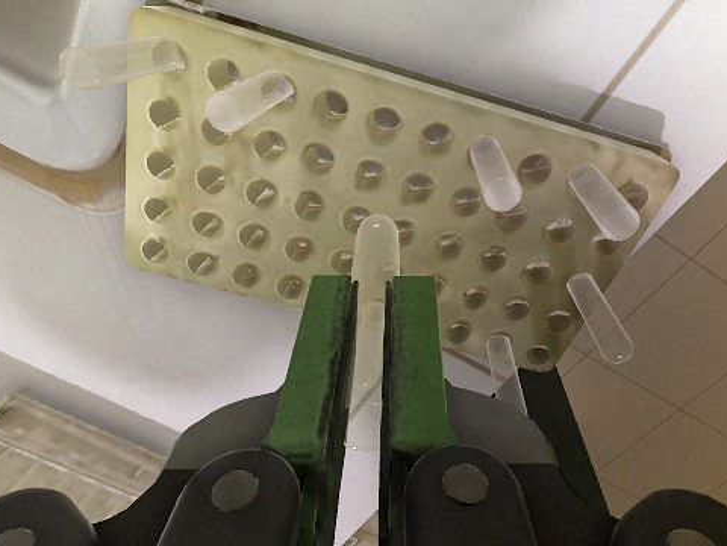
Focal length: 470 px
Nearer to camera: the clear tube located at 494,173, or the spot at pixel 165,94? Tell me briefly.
The clear tube located at 494,173, I think.
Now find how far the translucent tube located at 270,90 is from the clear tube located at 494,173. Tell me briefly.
About 8.0 centimeters apart.
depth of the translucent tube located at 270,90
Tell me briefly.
It's roughly 16.1 centimeters from the lens.
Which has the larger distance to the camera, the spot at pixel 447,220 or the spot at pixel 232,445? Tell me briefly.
That's the spot at pixel 447,220.
